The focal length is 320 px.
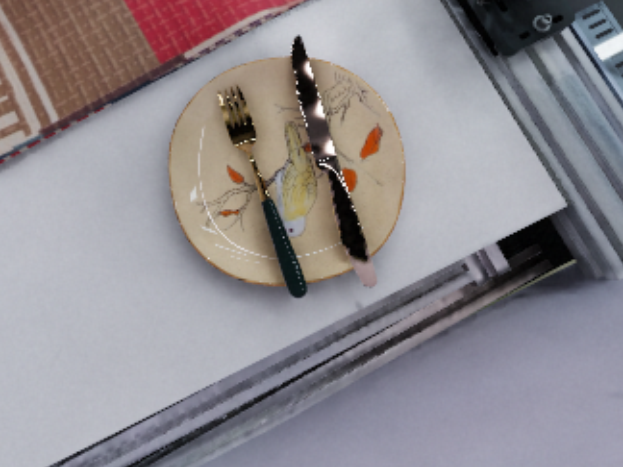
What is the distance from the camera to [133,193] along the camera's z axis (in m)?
0.27

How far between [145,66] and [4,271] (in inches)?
9.10

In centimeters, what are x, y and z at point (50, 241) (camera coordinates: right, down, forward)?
(-24.1, 0.7, 25.8)

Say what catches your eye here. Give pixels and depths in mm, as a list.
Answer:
- utensil [293, 271]: 249 mm
- knife [331, 166]: 268 mm

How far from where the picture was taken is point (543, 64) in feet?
1.12

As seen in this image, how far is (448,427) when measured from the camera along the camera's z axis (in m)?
0.23

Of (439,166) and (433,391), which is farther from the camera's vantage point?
(439,166)

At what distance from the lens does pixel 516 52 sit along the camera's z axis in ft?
1.06

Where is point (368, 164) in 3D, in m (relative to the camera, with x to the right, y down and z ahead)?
(0.045, -0.061, 0.293)

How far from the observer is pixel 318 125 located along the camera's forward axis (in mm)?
271

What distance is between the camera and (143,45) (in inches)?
11.17

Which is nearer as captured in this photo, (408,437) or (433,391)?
(408,437)

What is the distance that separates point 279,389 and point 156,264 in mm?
180

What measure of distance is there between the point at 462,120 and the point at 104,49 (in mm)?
347

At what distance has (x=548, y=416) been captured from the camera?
0.692ft

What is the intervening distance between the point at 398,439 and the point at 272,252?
162mm

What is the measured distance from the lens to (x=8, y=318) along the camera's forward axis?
246mm

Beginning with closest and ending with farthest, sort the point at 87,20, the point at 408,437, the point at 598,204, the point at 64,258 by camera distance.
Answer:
the point at 408,437 < the point at 64,258 < the point at 87,20 < the point at 598,204
